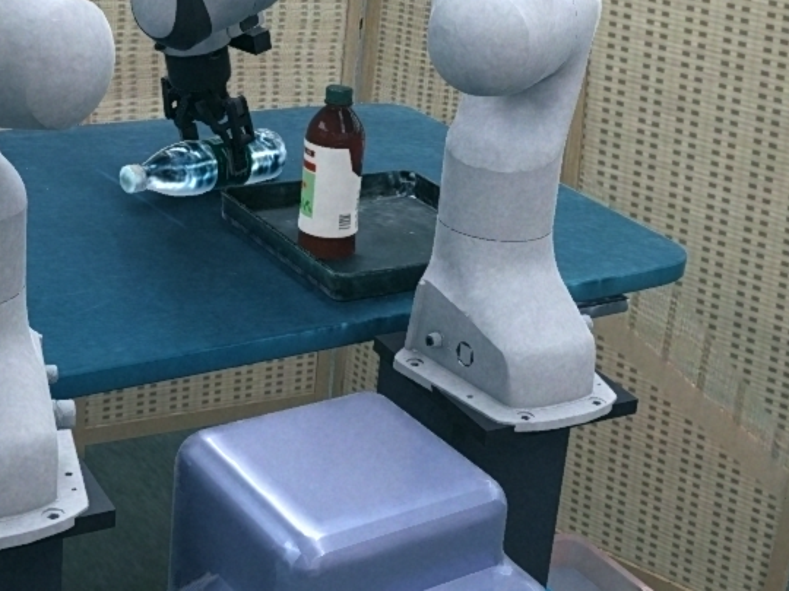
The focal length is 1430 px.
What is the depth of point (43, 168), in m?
1.778
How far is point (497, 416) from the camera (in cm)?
125.9
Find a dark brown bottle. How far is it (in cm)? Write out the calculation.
Location: (322, 191)
Edge pixels: (326, 259), (337, 105)
Apparent span = √((337 − 326)² + (259 − 105)²) = 154 px
Real span ≈ 17.4 cm
Depth = focal length × real span / apparent span = 1430 × 17.4 / 154 = 161.6 cm
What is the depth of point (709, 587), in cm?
221.9
